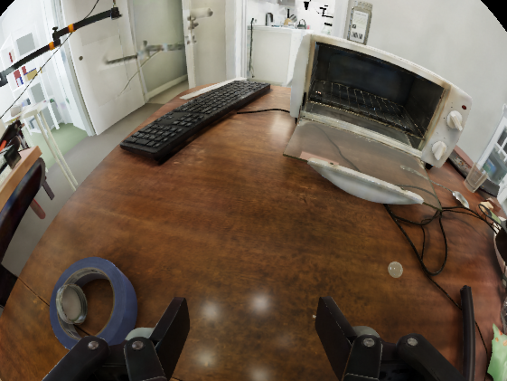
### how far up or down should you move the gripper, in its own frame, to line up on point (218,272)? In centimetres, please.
Down by 2.8 cm.

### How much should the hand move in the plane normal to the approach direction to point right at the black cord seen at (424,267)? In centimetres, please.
Right by 23.3 cm and down by 3.4 cm.

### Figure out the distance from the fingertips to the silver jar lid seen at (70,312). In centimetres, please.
20.4 cm.

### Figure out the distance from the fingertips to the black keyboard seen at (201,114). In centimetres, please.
42.1 cm.

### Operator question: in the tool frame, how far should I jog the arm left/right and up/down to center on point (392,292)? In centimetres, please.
Right by 16.8 cm and down by 5.3 cm.

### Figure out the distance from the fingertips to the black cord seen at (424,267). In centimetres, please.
25.4 cm.

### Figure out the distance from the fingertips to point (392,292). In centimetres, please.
19.5 cm.

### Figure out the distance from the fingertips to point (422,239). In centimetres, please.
29.5 cm.

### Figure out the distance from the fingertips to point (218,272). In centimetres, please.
11.5 cm.

